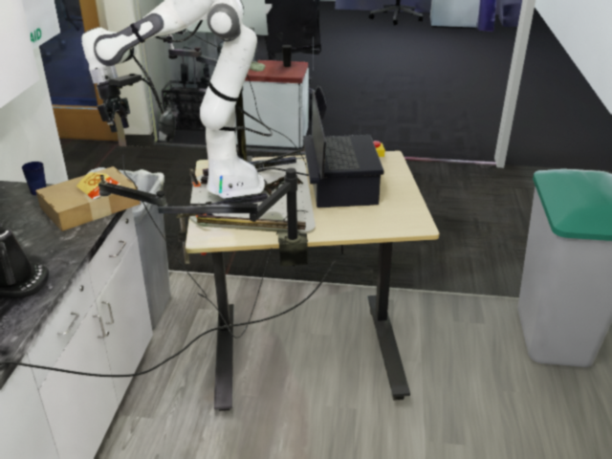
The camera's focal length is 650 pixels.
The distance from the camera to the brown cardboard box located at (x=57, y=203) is 2.38 m.
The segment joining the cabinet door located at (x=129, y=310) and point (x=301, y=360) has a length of 0.83 m.
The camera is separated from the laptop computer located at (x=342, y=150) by 2.53 m.
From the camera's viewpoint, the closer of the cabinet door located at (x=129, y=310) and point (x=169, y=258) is the cabinet door located at (x=129, y=310).
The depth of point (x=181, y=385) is 2.88 m.
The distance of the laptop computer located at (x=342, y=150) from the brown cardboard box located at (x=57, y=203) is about 1.09 m.
